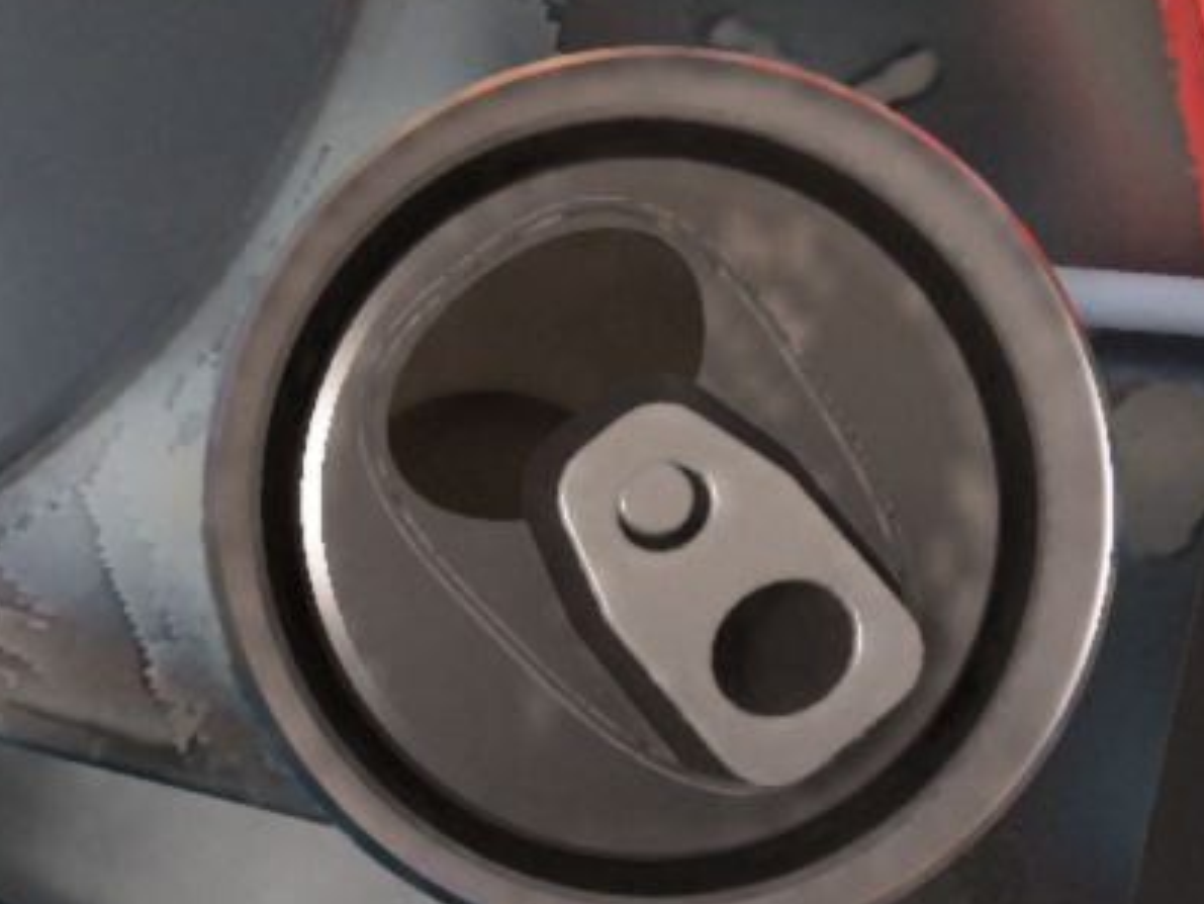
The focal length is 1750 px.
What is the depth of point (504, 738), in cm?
10.0
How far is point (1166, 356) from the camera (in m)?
0.23
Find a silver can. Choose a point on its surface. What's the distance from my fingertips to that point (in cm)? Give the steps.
Where the fingertips would meet: at (328, 745), depth ≈ 7.6 cm
Silver can: at (674, 593), depth ≈ 9.8 cm
Forward = object depth - fingertip depth = 9.8 - 7.6 = 2.2 cm
Right of the fingertips ≈ 1.9 cm
Down from the fingertips ≈ -0.6 cm
Straight-line distance = √(forward² + right² + down²) = √(2.2² + 1.9² + (-0.6)²) = 3.0 cm
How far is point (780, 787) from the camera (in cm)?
10.0
